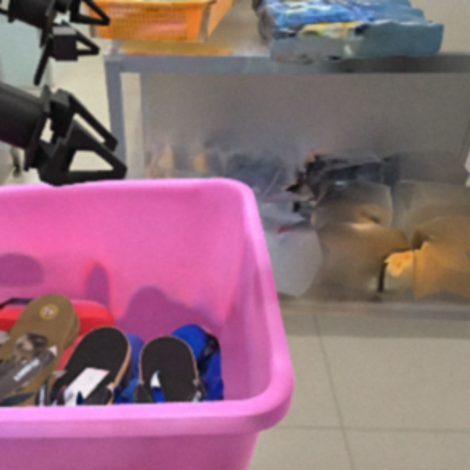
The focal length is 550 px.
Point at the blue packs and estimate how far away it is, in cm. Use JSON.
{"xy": [284, 23], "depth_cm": 105.8}
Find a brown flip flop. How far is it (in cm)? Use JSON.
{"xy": [54, 321], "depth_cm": 76.4}
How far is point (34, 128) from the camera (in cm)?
56.2
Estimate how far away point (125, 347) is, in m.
0.754
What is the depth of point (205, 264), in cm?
79.7
